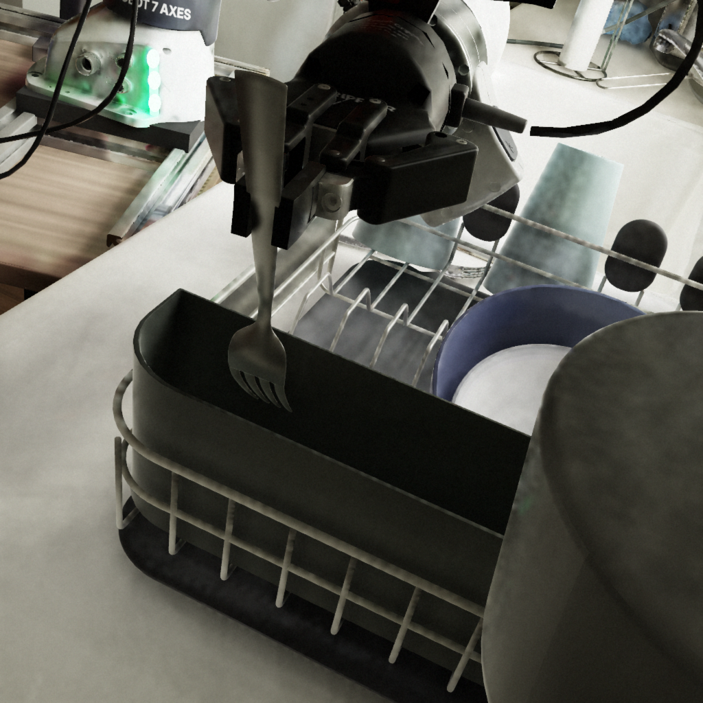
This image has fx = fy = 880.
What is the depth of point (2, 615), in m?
0.45
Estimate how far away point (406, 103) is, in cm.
41.8
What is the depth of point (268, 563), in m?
0.43
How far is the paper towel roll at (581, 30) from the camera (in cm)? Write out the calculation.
Real span ≈ 5.0 cm
Edge pixels: (570, 26), (599, 37)
Span in pixels = √((599 - 570)² + (37 - 26)²) = 31 px
Distance from the camera = focal length × real span / span in pixels = 880 × 5.0 / 31 = 141.9 cm
